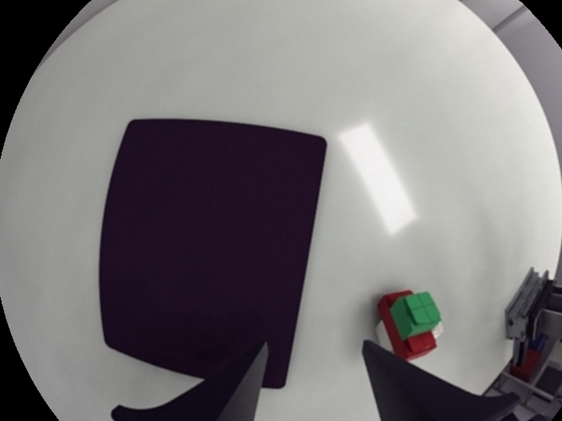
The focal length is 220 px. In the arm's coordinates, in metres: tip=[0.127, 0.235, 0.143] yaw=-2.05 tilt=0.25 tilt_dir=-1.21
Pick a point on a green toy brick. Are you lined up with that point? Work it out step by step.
Green toy brick: at (420, 311)
Where the gripper would land: (297, 304)
Error right in the image ≈ 0.088 m
Error up in the image ≈ 0.002 m
Image right, in the arm's axes = (cos(yaw), sin(yaw)) = (cos(-2.05), sin(-2.05)) = (-0.461, -0.887)
Image up, in the arm's axes = (-sin(yaw), cos(yaw)) = (0.887, -0.461)
Move = error right · image right + error up · image up = 0.088 · (-0.461, -0.887) + 0.002 · (0.887, -0.461) = (-0.039, -0.079) m
New position = tip + move = (0.127, 0.235) + (-0.039, -0.079) = (0.088, 0.156) m
Distance to move = √((-0.039)² + (-0.079)²) = 0.088 m
Lined up (within 0.02 m)? 0.088 ≥ 0.02, so no
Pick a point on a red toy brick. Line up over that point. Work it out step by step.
Red toy brick: at (408, 345)
Where the gripper would land: (297, 304)
Error right in the image ≈ 0.080 m
Error up in the image ≈ -0.027 m
Image right, in the arm's axes = (cos(yaw), sin(yaw)) = (cos(-2.05), sin(-2.05)) = (-0.461, -0.887)
Image up, in the arm's axes = (-sin(yaw), cos(yaw)) = (0.887, -0.461)
Move = error right · image right + error up · image up = 0.080 · (-0.461, -0.887) + (-0.027) · (0.887, -0.461) = (-0.061, -0.059) m
New position = tip + move = (0.127, 0.235) + (-0.061, -0.059) = (0.066, 0.176) m
Distance to move = √((-0.061)² + (-0.059)²) = 0.085 m
Lined up before the move (within 0.02 m)? 0.085 ≥ 0.02, so no
